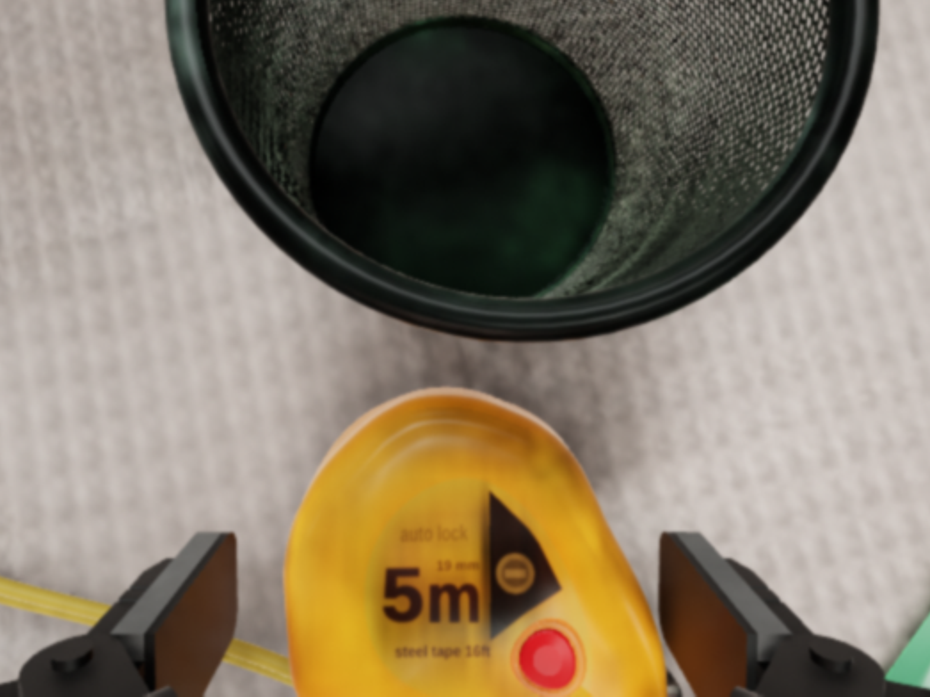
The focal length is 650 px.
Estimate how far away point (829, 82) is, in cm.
7.6
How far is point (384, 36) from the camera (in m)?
0.166
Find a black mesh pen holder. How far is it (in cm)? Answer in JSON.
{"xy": [498, 144], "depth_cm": 16.7}
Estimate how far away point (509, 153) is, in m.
0.167
